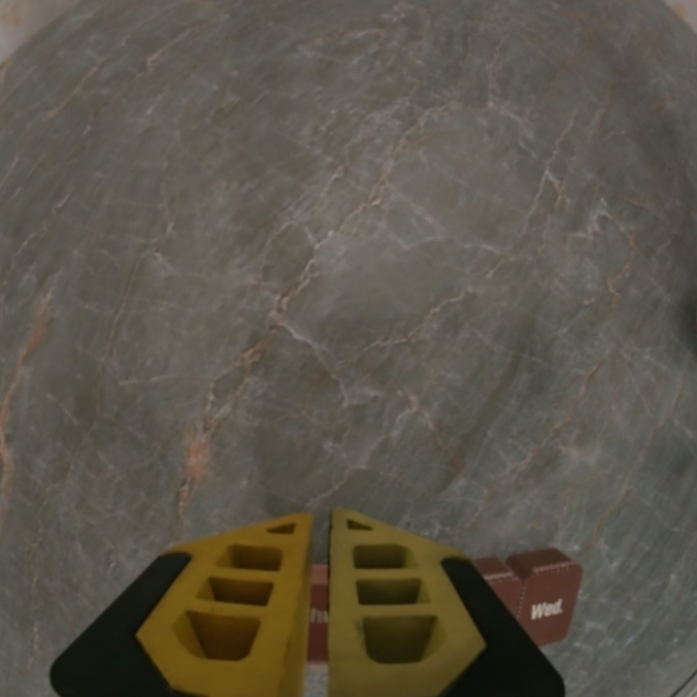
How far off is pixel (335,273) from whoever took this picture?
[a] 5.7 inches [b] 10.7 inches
[a] 5.7 inches
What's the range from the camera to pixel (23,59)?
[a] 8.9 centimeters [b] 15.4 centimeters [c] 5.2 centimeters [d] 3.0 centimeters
[b] 15.4 centimeters
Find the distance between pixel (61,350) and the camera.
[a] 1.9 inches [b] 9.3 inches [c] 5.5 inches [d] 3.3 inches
[c] 5.5 inches
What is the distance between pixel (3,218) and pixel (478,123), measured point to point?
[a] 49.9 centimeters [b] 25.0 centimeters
[b] 25.0 centimeters
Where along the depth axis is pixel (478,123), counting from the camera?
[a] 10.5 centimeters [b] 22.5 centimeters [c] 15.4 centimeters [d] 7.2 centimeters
[c] 15.4 centimeters
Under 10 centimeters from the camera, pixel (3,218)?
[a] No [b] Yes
[a] No
